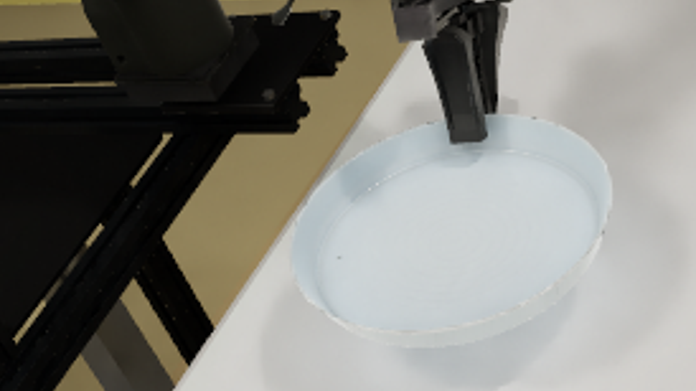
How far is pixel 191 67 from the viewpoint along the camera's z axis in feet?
3.58

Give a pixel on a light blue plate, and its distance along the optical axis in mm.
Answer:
(453, 224), 803 mm

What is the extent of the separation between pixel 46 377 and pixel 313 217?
316mm

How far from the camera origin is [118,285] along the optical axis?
109.7 cm

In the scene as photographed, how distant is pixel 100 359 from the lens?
1.26 metres

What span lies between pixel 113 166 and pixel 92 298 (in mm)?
145

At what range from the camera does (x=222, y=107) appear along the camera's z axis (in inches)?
44.39

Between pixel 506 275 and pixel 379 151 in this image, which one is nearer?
pixel 506 275

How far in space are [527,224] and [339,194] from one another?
0.12 meters

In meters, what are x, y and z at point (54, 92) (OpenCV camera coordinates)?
(-0.254, -0.089, 1.259)

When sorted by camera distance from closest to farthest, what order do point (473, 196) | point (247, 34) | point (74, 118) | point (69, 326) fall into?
point (473, 196)
point (69, 326)
point (247, 34)
point (74, 118)

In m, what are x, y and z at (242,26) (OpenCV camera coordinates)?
(-0.081, -0.130, 1.120)

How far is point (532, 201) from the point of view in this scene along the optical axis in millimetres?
799

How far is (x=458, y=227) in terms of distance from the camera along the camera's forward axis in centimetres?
80.0

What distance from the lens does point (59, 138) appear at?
49.00 inches

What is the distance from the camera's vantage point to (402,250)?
798 millimetres

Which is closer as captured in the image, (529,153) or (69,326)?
(529,153)

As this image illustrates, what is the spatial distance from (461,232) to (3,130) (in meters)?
0.62
